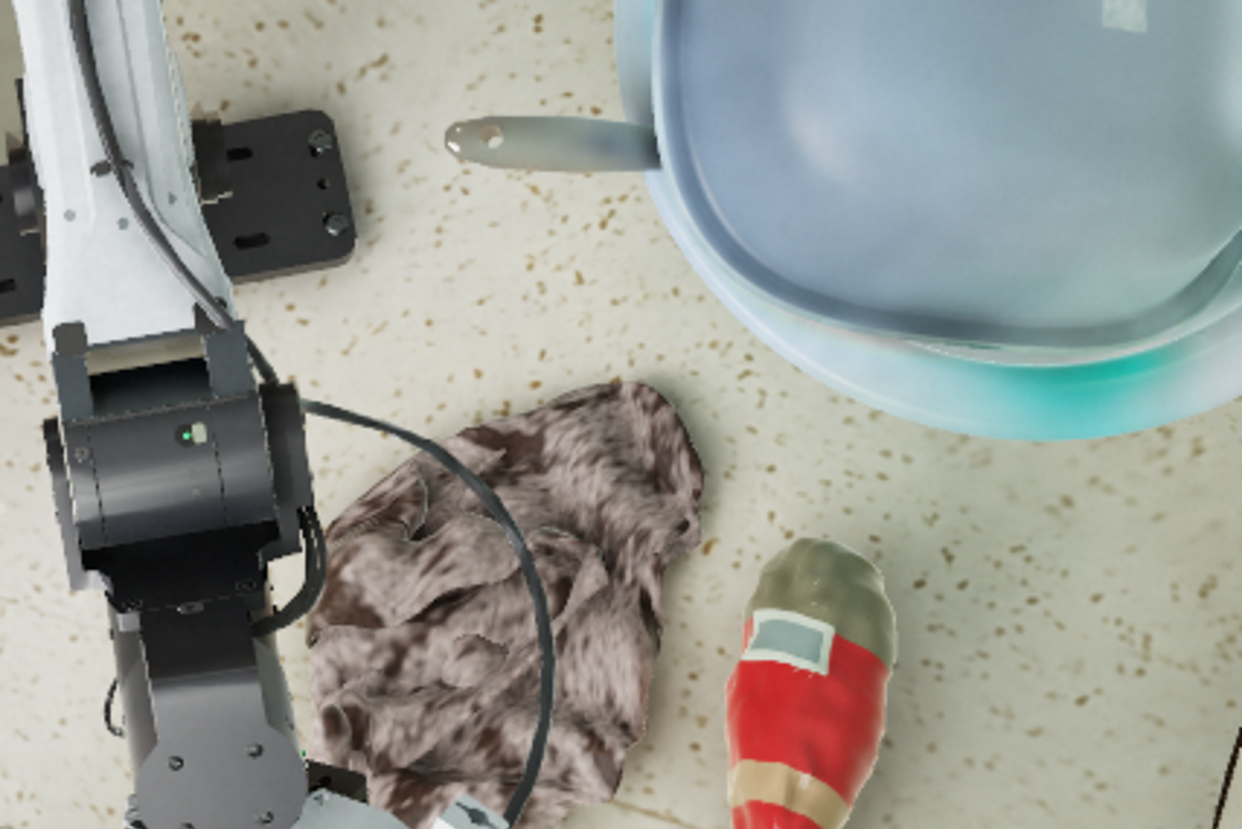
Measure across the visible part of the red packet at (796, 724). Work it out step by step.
True size ~ 6.3 cm
Opposite edges: (727, 714), (881, 738)
Size in the image = sqrt((881 - 727)**2 + (738 - 714)**2) = 156 px
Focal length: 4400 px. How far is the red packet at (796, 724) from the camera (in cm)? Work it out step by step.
Depth = focal length * true size / size in the image = 4400 * 6.3 / 156 = 177.7 cm
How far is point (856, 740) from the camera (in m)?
1.775
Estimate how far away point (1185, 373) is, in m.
1.764
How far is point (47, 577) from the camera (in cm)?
188.3
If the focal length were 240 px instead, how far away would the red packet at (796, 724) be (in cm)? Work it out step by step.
Depth = focal length * true size / size in the image = 240 * 6.3 / 156 = 9.7 cm
